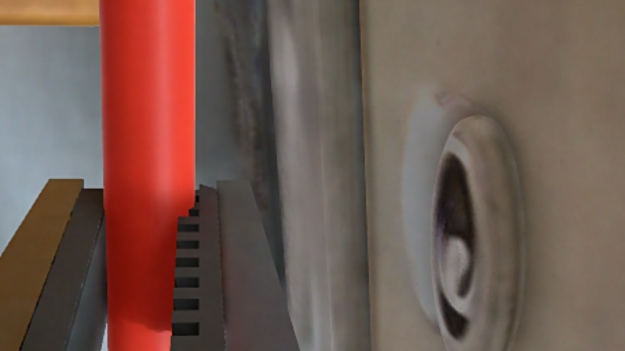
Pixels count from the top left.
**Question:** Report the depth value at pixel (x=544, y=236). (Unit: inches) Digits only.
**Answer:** 14

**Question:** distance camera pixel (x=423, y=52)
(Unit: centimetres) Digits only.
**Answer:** 39

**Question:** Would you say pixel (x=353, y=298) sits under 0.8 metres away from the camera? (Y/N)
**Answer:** Y.

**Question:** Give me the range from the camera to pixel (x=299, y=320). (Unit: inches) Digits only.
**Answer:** 20

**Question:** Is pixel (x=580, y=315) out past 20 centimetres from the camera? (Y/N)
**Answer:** Y.

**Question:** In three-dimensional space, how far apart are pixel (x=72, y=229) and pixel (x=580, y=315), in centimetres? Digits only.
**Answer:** 30

